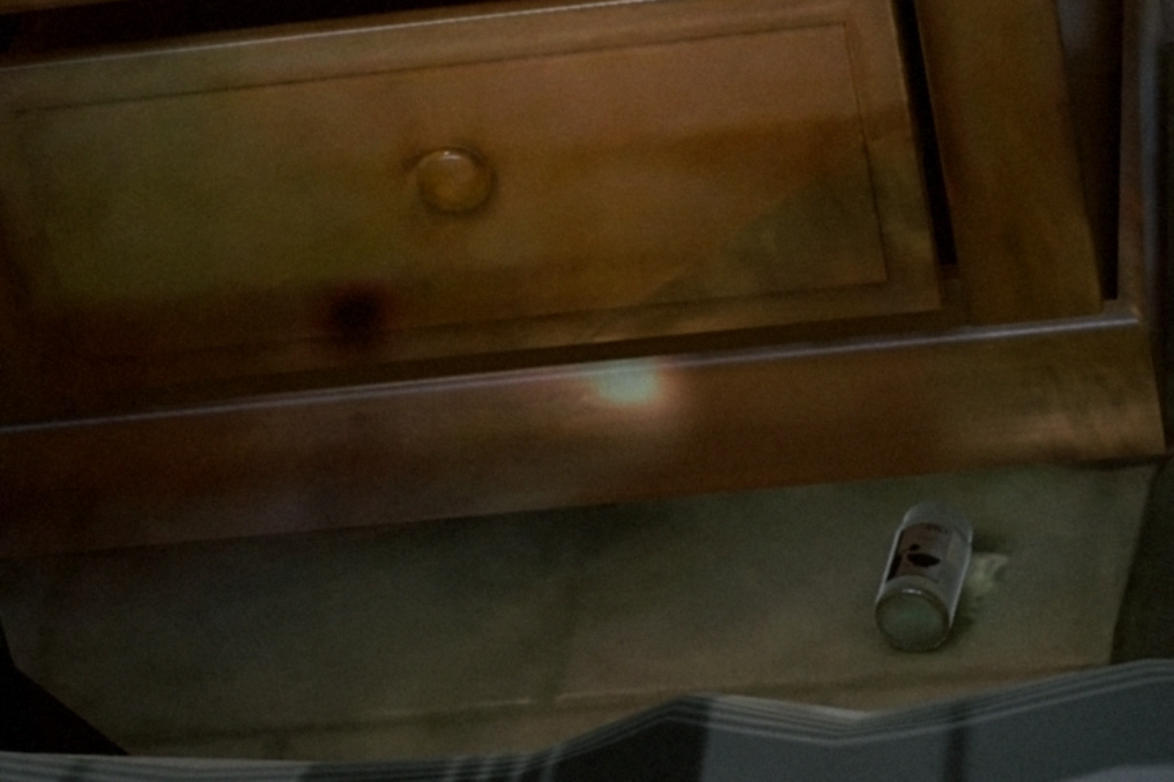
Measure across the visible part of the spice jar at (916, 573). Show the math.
Actual span ≈ 4.2 cm
Endpoints: (887, 564), (960, 586)
Span in pixels = √((960 − 887)² + (586 − 564)²) = 76 px
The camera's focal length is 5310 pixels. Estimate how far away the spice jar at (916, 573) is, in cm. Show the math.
Depth = focal length × actual span ÷ span in pixels = 5310 × 4.2 ÷ 76 = 293.4 cm
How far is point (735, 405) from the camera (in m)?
3.099
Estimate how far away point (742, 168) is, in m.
2.975
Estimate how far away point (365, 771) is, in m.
1.861
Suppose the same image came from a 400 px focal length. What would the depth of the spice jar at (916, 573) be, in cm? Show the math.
Depth = focal length × actual span ÷ span in pixels = 400 × 4.2 ÷ 76 = 22.1 cm
